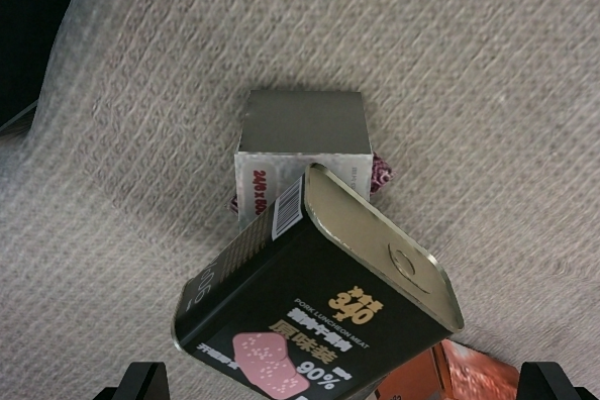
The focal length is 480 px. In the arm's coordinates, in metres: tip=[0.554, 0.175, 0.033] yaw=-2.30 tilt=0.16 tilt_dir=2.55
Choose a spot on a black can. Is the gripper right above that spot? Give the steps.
Black can: at (277, 324)
Spot straight below the gripper: (328, 164)
Offset right in the picture ≈ -0.023 m
Offset up in the picture ≈ -0.050 m
Picture right, in the arm's axes = (cos(yaw), sin(yaw)) = (cos(-2.30), sin(-2.30)) = (-0.666, -0.746)
Picture up, in the arm's axes = (-sin(yaw), cos(yaw)) = (0.746, -0.666)
Move = offset right · picture right + offset up · picture up = -0.023 · (-0.666, -0.746) + (-0.050) · (0.746, -0.666) = (-0.022, 0.050) m
New position = tip + move = (0.554, 0.175) + (-0.022, 0.050) = (0.532, 0.225) m
Distance to move = √((-0.022)² + 0.050²) = 0.055 m
Lined up (within 0.02 m)? 0.055 ≥ 0.02, so no
